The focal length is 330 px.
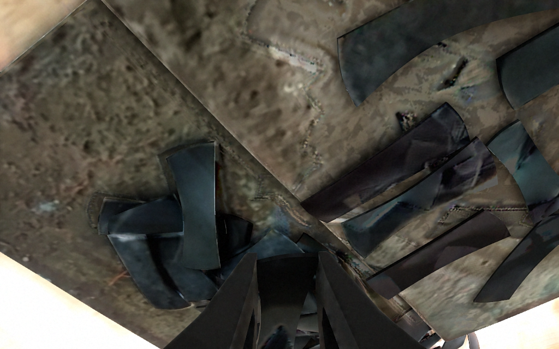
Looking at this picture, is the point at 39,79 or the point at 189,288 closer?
the point at 39,79

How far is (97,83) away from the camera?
0.110 meters

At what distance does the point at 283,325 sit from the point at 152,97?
0.089m

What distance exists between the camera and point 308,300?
0.145m

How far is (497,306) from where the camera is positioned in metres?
0.164

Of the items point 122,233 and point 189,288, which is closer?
point 122,233

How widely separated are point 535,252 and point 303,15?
0.139 metres

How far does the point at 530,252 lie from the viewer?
0.141 meters

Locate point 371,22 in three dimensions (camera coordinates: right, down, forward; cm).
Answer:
(2.4, -4.0, 8.6)

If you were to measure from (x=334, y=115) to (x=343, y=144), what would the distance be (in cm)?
1.1

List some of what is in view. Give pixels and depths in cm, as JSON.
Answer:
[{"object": "dark strap", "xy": [400, 211], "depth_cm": 12.3}]

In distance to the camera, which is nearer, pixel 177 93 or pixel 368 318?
pixel 368 318

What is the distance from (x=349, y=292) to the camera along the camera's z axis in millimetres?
68

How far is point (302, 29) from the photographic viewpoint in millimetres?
88

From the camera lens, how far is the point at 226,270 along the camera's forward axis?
0.153m

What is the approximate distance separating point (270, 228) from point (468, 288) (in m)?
0.098

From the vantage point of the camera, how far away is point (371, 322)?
0.187 ft

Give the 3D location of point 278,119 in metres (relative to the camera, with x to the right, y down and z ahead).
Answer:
(0.000, -0.017, 0.102)
